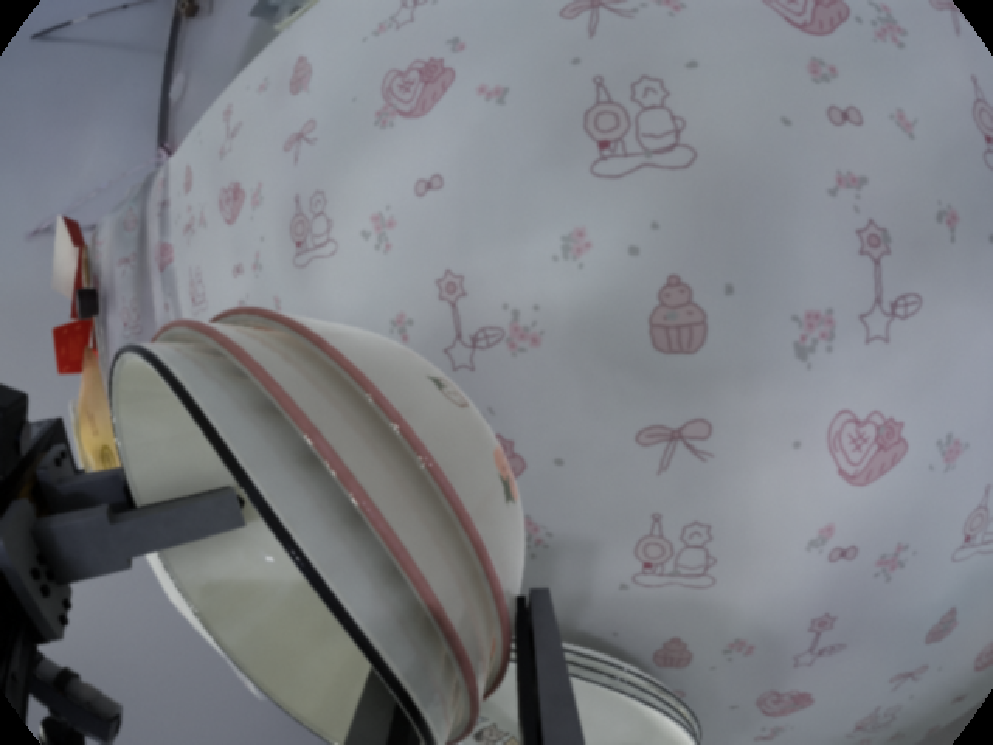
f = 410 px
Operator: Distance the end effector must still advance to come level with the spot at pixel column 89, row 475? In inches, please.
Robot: ~0.7 in
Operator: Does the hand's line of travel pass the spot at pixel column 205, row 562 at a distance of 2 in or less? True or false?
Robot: false
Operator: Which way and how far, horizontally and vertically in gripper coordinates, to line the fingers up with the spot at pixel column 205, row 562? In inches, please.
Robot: 3.9 in left, 0.9 in down
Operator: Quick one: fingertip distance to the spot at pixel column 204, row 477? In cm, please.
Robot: ~10.2 cm
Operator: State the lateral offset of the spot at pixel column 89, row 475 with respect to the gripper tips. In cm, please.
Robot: 14.6 cm left
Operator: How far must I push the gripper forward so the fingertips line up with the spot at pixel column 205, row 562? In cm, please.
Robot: ~2.5 cm
